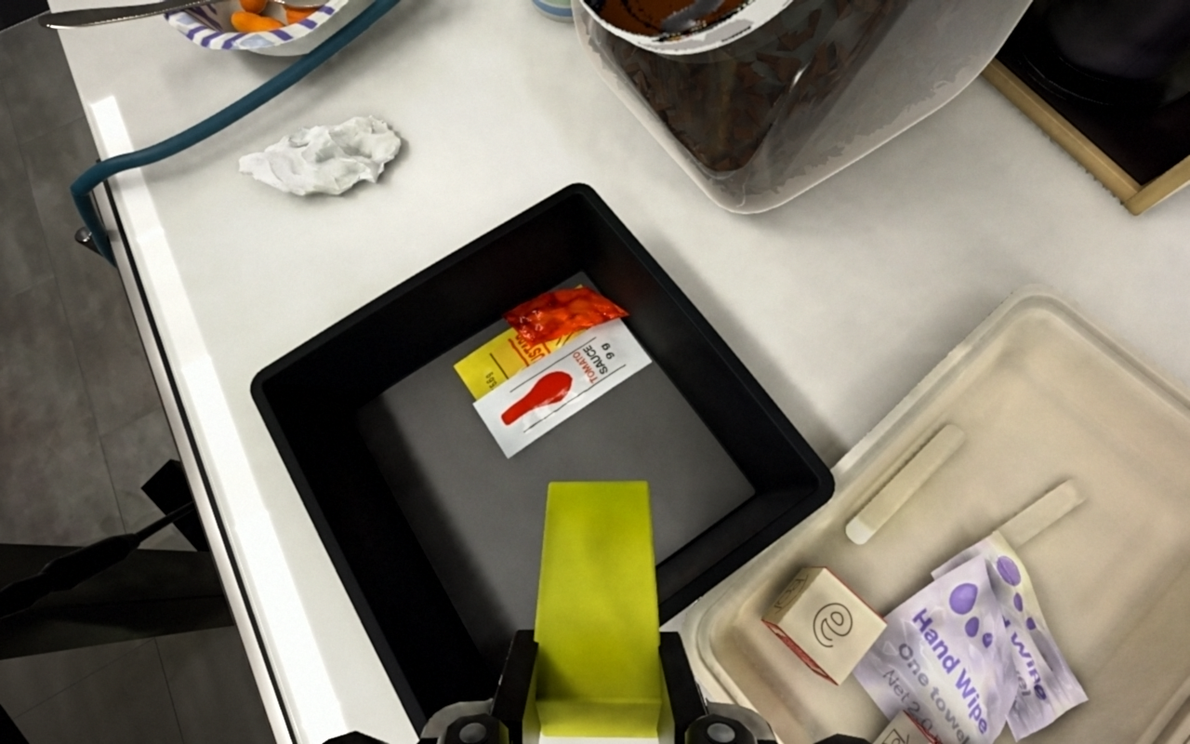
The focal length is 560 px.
Along its longest axis, how long is the crumpled white napkin seen at (363, 144)? Measure in m. Leave out the unit.
0.085
check: width of the crumpled white napkin seen at (363, 144) < 0.061 m? Answer yes or no.
Yes
Along the viewing direction, how far away is the wooden stick seen at (915, 468)? Measure in m. Leave out the unit.
0.255
